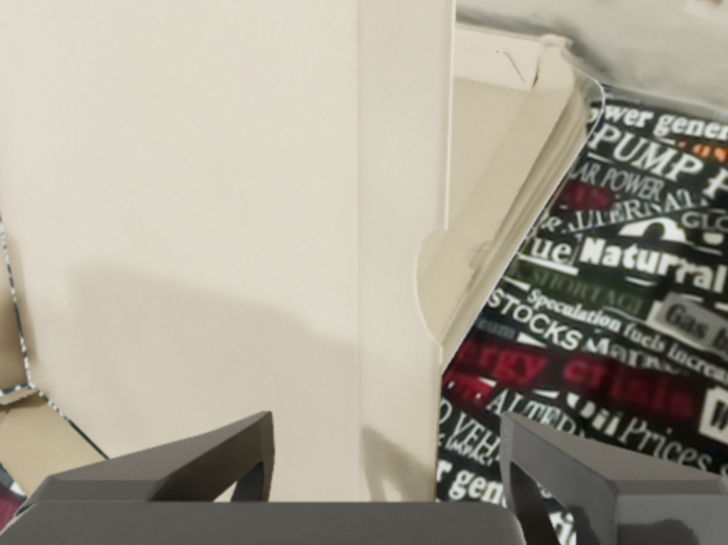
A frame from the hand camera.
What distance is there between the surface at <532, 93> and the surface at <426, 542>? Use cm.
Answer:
54.5
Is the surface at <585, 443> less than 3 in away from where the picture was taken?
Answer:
No.
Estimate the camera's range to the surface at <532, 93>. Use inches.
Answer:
22.8
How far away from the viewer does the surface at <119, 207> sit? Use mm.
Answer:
296
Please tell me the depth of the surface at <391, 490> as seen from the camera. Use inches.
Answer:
7.3
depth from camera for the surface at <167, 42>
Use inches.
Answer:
9.3
